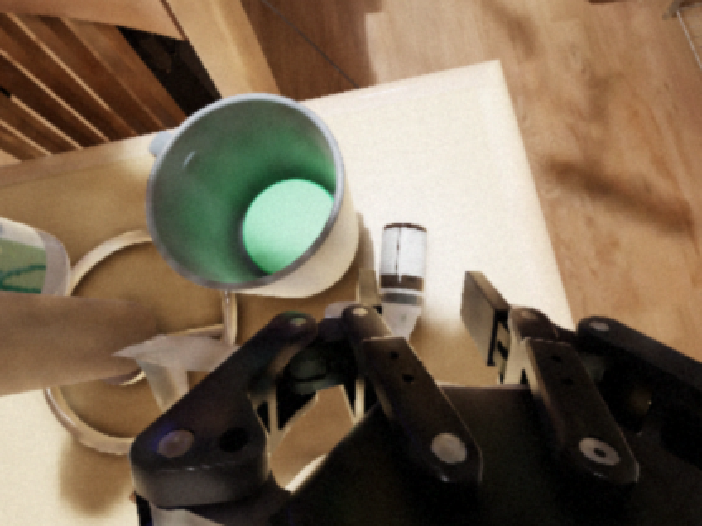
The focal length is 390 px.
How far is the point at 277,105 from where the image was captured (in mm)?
171

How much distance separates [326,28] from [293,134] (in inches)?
47.02

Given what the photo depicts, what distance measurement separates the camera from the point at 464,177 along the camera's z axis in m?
0.240

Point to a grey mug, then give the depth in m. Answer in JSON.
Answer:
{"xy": [197, 243], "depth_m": 0.194}

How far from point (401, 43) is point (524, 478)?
4.181ft

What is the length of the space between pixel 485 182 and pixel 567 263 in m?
0.847

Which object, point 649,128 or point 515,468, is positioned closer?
point 515,468

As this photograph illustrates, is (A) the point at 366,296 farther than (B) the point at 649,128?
No

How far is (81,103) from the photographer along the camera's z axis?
358mm

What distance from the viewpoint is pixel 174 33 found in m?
0.226

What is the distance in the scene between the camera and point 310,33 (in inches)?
46.48

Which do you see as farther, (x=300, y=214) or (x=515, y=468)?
(x=300, y=214)

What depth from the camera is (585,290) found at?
944 millimetres

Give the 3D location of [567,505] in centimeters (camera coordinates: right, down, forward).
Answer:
(3.5, 3.8, 6.7)

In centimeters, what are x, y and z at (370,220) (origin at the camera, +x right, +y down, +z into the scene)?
(1.2, -2.9, 24.4)

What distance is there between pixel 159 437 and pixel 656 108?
1.305 meters

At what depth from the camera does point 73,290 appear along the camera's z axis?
10.48 inches

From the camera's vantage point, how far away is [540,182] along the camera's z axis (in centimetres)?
100.1

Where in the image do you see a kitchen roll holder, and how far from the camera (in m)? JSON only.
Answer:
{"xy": [91, 437], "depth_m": 0.238}
